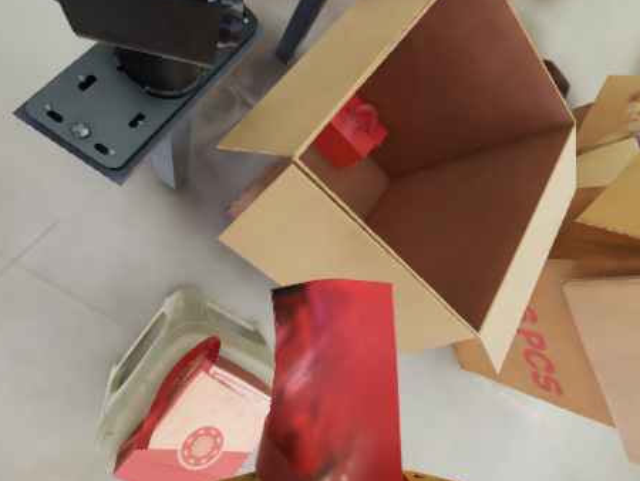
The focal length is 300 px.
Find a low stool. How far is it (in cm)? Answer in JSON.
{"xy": [162, 352], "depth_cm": 43.3}
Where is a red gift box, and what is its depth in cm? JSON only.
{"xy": [329, 419], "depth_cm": 12.6}
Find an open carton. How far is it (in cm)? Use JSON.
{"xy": [509, 188], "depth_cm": 53.8}
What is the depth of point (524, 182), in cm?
52.1
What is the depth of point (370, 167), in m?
0.947
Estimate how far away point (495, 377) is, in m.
0.986
